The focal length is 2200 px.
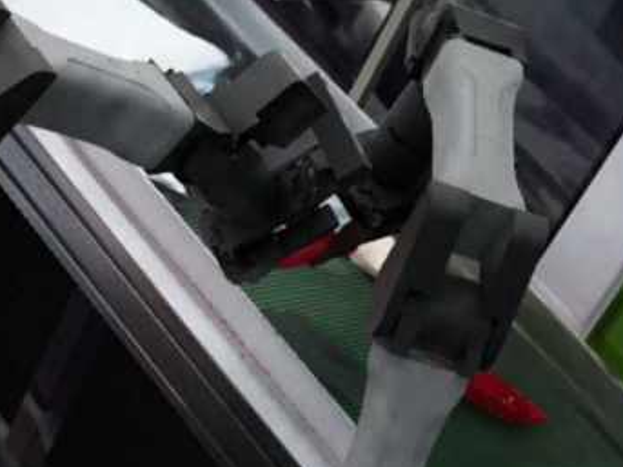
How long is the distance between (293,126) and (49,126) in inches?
9.53

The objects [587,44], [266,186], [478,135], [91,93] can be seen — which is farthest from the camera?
[587,44]

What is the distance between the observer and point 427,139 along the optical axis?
69.79 inches

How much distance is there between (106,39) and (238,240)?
1.687 ft

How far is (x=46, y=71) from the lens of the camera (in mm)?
1403

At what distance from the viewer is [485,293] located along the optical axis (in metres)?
1.55

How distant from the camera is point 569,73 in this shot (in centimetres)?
213.5

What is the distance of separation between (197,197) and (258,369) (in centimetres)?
18.7

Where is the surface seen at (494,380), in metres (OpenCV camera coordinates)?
(0.165, 0.132, 1.982)

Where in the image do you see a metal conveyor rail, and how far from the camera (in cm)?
(287,433), 183.1 cm

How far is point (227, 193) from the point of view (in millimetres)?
1685

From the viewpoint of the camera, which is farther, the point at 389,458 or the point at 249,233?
the point at 249,233

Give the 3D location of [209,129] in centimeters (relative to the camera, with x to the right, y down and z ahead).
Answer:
(-7.3, -7.5, 159.3)

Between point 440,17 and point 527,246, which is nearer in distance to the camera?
point 527,246

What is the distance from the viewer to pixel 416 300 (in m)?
1.55

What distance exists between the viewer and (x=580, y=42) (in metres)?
2.12

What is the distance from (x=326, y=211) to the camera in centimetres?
176.3

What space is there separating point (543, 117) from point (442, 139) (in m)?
0.55
